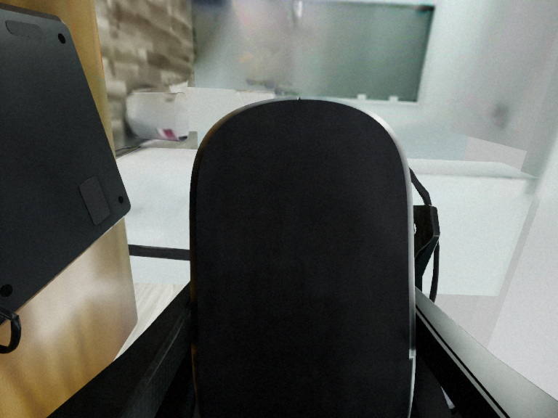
Q: farther from camera: the computer mouse at (328, 287) or the white bin at (147, 123)?
A: white bin
Q: Depth reading at the surface at (208, 271) in centimetres?
A: 7.6
Q: What's the depth of the surface at (265, 205) in this frame in centimetres?
A: 7.7
